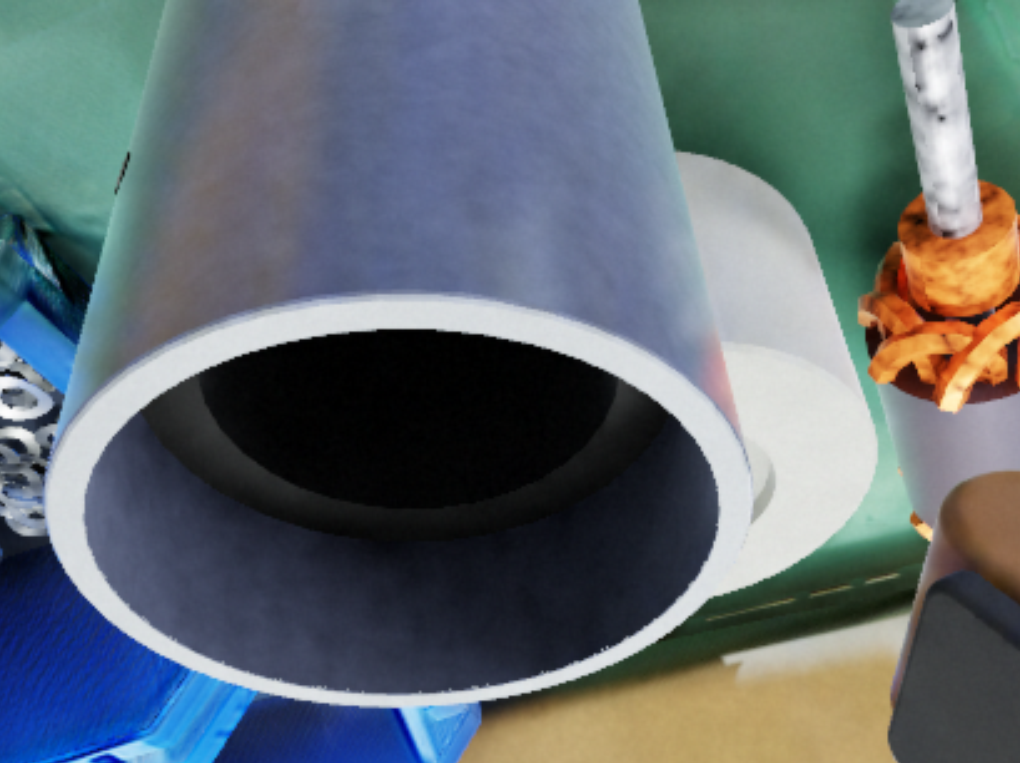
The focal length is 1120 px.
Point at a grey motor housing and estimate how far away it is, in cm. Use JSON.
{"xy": [514, 492], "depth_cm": 15.3}
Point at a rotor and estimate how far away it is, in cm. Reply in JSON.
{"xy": [1018, 362], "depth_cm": 22.5}
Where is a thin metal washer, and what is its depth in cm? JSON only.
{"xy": [38, 410], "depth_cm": 25.5}
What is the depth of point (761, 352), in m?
0.194
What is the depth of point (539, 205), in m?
0.103
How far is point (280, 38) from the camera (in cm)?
11.7
